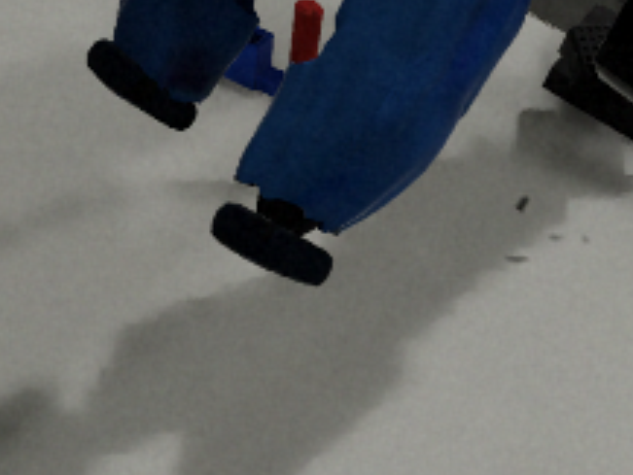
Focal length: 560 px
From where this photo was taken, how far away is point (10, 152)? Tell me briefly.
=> Looks like 0.244 m.
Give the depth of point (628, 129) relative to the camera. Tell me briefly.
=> Looks like 0.331 m.
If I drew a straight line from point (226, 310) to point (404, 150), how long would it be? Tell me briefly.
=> 0.140 m
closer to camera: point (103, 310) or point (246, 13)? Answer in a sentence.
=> Point (246, 13) is closer to the camera.
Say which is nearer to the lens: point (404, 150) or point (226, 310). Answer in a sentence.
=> The closer one is point (404, 150).
